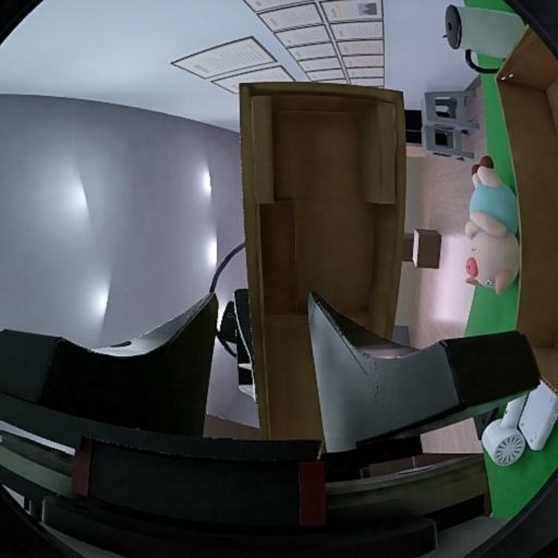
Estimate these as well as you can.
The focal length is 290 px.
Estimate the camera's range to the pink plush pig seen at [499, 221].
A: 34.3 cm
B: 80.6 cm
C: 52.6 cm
A

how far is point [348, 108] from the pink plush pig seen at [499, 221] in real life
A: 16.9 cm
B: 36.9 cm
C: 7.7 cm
B

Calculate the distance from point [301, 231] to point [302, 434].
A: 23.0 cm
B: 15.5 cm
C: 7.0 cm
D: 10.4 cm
B

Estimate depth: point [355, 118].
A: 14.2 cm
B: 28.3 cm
A

